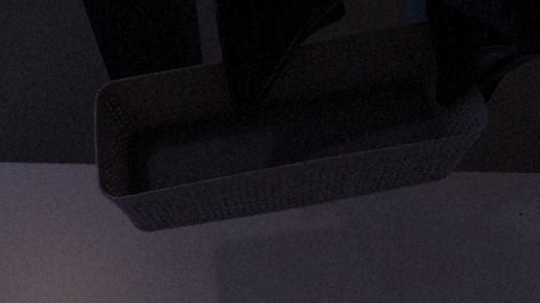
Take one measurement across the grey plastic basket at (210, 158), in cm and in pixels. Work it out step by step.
Real size ≈ 25.5 cm
Edge pixels: (96, 165), (481, 90)
Size in the image = sqrt((481 - 96)^2 + (165 - 90)^2) = 392 px
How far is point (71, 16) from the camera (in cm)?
173.5
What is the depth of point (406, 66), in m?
0.396
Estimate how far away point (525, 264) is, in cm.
49.0
